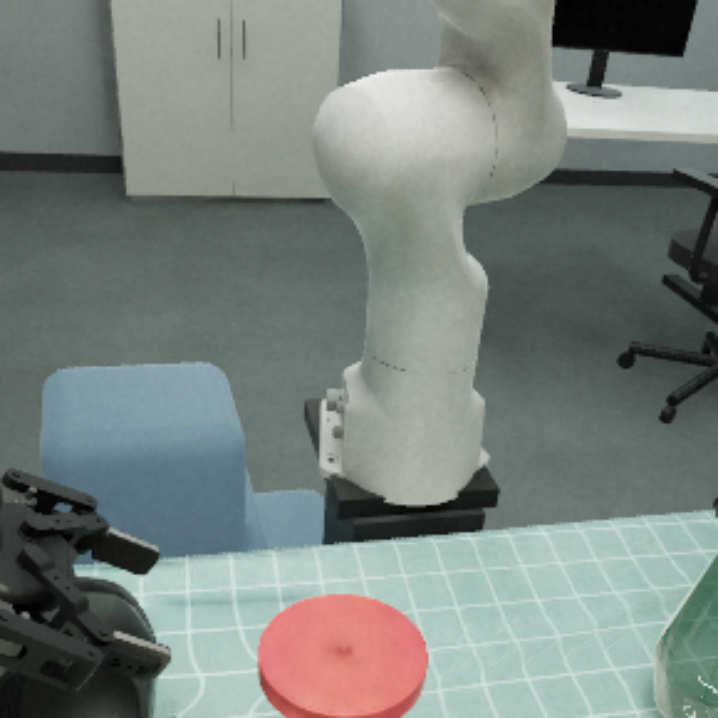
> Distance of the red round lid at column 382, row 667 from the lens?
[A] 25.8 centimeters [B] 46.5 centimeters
[B] 46.5 centimeters
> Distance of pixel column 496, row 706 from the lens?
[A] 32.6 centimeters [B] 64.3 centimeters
[B] 64.3 centimeters
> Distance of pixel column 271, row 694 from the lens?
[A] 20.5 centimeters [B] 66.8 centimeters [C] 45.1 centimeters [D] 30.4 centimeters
[C] 45.1 centimeters
